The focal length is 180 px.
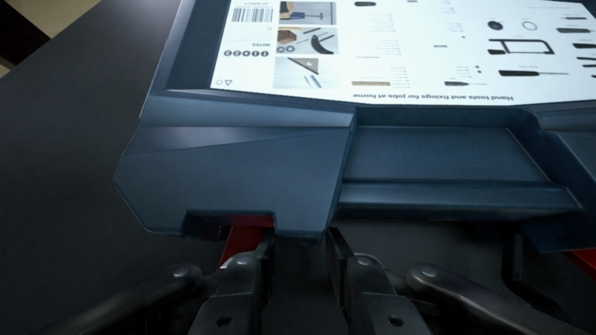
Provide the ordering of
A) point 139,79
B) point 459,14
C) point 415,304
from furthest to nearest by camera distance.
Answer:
point 139,79, point 459,14, point 415,304

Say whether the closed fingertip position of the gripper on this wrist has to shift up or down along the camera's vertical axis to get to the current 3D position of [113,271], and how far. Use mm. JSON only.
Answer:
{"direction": "down", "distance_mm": 44}

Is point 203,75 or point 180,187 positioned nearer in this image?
point 180,187

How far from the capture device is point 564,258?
16.1 cm

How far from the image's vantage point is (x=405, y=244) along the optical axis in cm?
16.6

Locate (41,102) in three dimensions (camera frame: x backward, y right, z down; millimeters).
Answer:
(-226, -318, -80)

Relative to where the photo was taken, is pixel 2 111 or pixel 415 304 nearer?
pixel 415 304

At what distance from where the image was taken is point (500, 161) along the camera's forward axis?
0.111 meters

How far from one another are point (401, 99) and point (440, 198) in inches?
2.46

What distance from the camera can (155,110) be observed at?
110 millimetres

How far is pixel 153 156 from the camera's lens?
0.320 ft

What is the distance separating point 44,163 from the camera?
196 mm

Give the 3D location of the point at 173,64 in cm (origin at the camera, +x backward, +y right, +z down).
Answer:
(-12.0, -8.2, -6.8)

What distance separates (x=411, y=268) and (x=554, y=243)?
0.129 metres

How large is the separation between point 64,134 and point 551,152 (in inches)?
16.77

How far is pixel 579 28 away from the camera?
13.9 cm

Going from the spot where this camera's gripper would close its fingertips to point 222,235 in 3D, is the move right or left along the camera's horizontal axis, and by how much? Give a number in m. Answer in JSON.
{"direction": "left", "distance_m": 0.057}

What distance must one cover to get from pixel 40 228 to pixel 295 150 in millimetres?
261

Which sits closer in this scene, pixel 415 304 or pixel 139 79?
pixel 415 304

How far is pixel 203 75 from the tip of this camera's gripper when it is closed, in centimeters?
12.6

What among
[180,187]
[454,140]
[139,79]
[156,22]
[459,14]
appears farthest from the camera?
[156,22]

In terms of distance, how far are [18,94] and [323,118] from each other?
39.3cm

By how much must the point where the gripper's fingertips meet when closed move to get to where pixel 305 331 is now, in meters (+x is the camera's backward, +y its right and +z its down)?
(-0.034, 0.003, 0.082)

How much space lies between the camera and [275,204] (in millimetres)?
90

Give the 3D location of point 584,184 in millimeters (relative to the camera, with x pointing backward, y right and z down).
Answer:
(-96, 151, 9)

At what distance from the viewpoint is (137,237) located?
169 mm

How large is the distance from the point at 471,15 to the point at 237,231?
0.249 m
